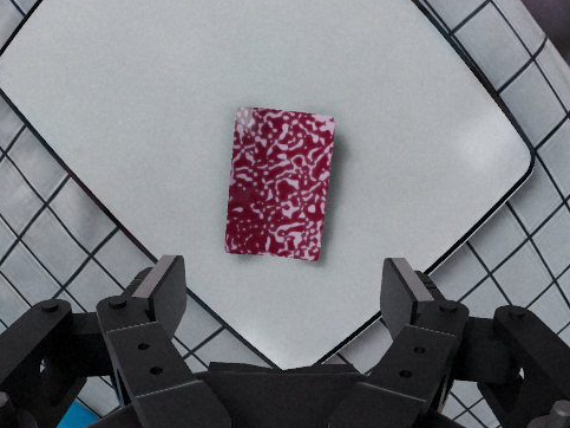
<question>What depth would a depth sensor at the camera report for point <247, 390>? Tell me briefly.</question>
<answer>It's about 7.8cm away.</answer>
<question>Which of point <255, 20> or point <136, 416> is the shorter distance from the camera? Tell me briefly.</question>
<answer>Point <136, 416> sits closer.</answer>
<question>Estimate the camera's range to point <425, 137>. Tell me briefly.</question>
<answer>Estimated at 23.8cm.</answer>
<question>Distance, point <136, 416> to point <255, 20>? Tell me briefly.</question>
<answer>About 21.0cm.</answer>
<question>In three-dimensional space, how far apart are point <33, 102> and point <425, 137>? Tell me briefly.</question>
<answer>The distance is about 24.5cm.</answer>
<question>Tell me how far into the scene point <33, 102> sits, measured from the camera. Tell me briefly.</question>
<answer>23.1cm from the camera.</answer>
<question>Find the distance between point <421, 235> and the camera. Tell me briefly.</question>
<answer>That's 25.3cm.</answer>
